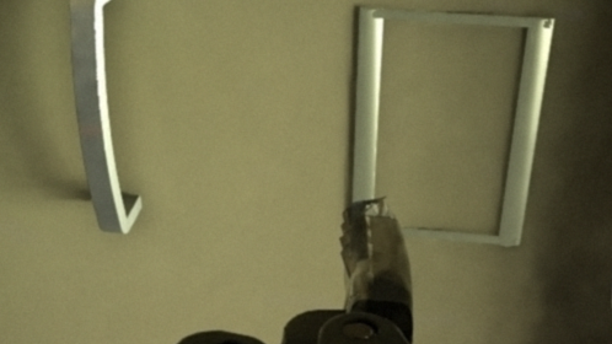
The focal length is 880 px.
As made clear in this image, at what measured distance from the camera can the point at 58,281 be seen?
1.204ft

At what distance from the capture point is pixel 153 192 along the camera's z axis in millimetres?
338

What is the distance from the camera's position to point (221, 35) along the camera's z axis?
0.302 m

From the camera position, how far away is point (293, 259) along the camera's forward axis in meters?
0.343

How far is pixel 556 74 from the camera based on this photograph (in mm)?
290

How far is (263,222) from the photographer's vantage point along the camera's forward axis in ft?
1.105

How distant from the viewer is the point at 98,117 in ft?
0.963

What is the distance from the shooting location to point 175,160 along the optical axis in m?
0.329
